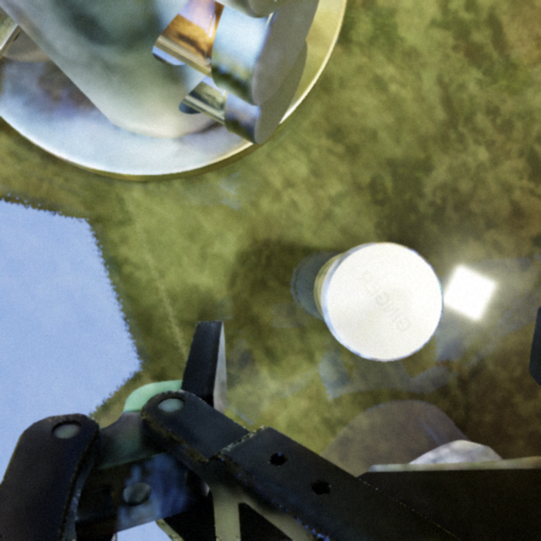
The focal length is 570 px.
side-to-side offset of the surface at (416, 440) from fingertips
Tell me briefly. -> Roughly 5.2 cm right.
Give me the side offset to the surface at (520, 68), measured from the fingertips. Tell me briefly. -> About 11.0 cm right, I think.
Figure out the three-component gripper-frame offset to the surface at (280, 154). Answer in a sentence. -> The surface at (280, 154) is 1.7 cm left, 2.7 cm up and 14.5 cm forward.
Find how much the surface at (416, 440) is above or below the end effector axis, per the wrist camera. Tell me briefly. -> 11.4 cm down in the tool frame.
Still short of the surface at (416, 440) after the jaws advance 20 cm straight ahead? -> nope
how far do I still have to push forward to be even with the surface at (520, 68)
Tell me briefly. -> 15.9 cm ahead.
